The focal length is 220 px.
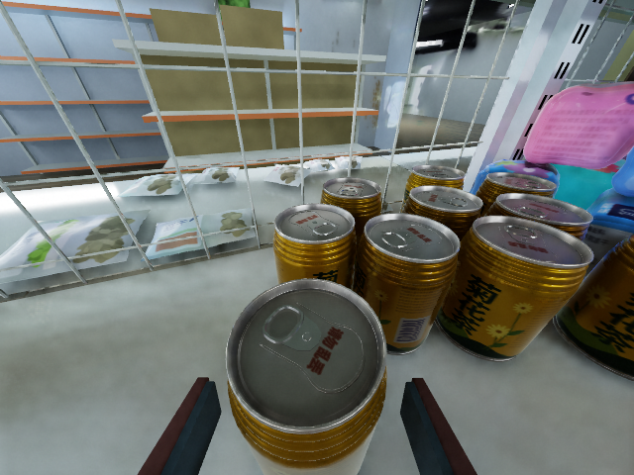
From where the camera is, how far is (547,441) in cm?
12.2

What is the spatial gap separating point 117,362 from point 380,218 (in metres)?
0.223

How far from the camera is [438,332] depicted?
7.10 inches

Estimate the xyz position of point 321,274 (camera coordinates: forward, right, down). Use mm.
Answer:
(144, 3, 25)

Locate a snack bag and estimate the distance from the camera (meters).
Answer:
(291,177), 0.425 meters

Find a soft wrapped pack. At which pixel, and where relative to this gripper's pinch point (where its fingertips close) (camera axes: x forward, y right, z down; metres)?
(590, 133), offset (0.134, 0.302, -0.177)

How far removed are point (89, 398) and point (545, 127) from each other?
1.641 ft

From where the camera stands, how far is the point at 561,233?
0.465ft

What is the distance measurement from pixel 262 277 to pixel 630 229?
32.6cm

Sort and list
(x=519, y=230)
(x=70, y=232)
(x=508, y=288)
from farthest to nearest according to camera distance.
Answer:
(x=70, y=232) → (x=519, y=230) → (x=508, y=288)

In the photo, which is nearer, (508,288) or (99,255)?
(508,288)

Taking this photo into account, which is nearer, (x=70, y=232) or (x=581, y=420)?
(x=581, y=420)

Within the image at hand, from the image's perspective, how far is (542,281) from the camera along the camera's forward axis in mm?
119

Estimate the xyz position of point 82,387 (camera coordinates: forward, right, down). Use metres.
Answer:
(0.147, -0.159, 0.102)

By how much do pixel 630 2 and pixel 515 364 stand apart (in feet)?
3.383

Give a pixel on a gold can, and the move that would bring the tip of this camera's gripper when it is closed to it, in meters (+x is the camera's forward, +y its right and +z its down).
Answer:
(286, 403), offset (-0.037, -0.006, -0.012)

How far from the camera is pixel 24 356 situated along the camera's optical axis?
0.165 m

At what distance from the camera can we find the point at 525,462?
116mm

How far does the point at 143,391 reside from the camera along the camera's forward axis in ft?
0.475

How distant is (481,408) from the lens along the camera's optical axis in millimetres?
136

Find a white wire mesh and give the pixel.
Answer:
[17, 35]
